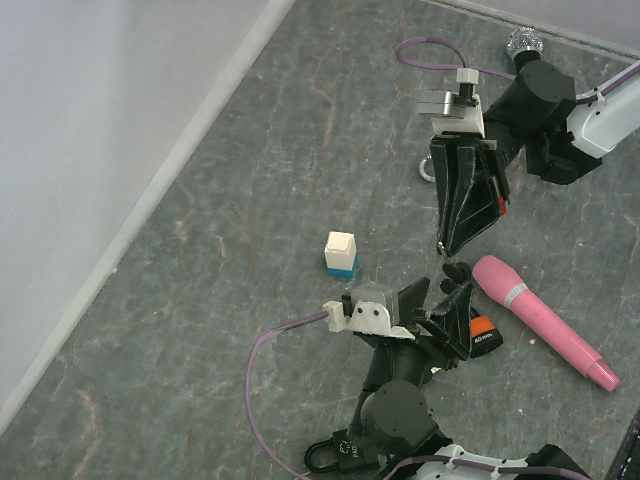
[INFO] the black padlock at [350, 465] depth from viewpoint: 6.5 feet
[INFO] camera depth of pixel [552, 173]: 6.2 feet
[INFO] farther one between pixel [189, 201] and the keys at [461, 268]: Pixel [189, 201]
